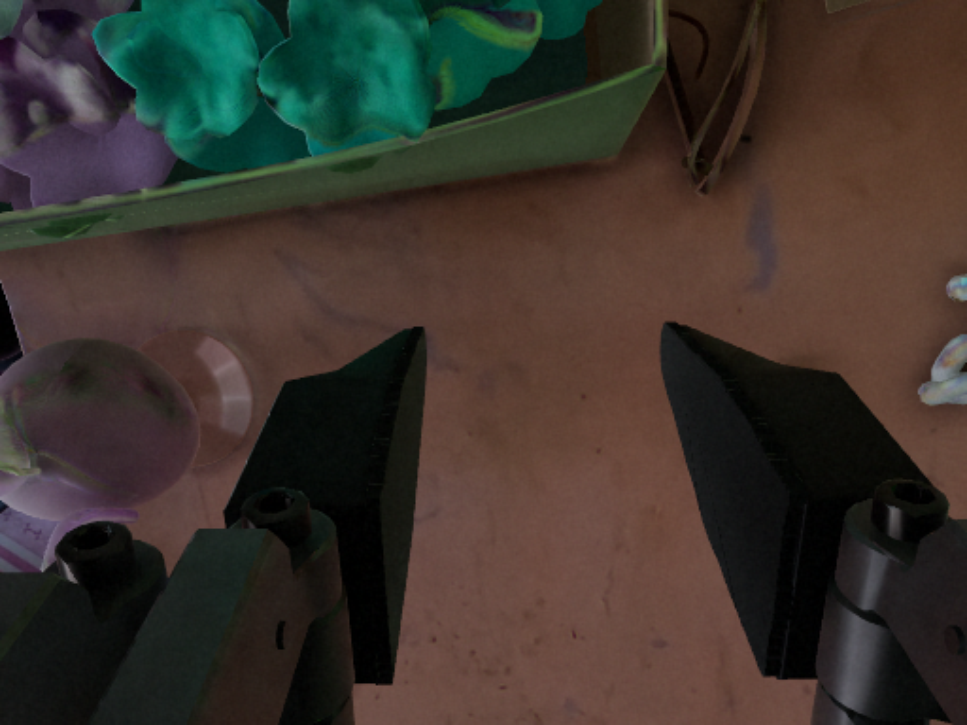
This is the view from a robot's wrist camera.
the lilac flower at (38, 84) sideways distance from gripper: left by 0.11 m
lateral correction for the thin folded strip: right by 0.07 m
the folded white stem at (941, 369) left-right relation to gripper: right
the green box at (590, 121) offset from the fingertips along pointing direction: 0.09 m
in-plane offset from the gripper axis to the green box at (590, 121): right by 0.02 m, up by 0.02 m
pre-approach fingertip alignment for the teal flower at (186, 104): left by 0.07 m, up by 0.03 m
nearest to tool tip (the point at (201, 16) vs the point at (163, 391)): the point at (201, 16)
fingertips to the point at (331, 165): 0.07 m
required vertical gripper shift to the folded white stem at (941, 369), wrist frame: down by 0.07 m
